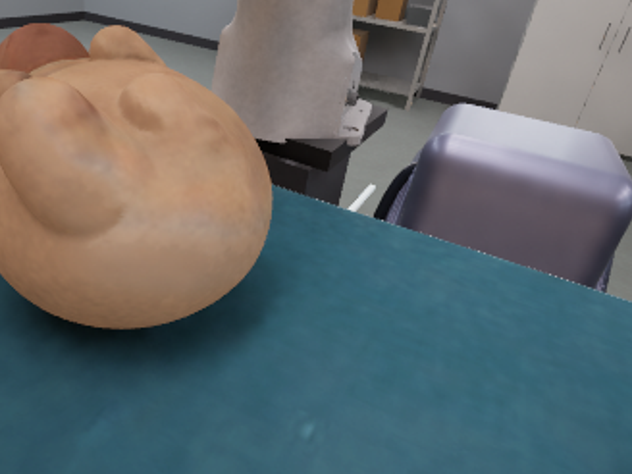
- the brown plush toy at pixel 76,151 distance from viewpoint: 17.7 cm.
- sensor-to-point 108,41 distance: 24.8 cm.
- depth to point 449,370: 28.7 cm.
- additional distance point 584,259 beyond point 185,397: 32.8 cm.
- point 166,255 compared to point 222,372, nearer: Point 166,255.
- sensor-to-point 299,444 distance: 22.5 cm.
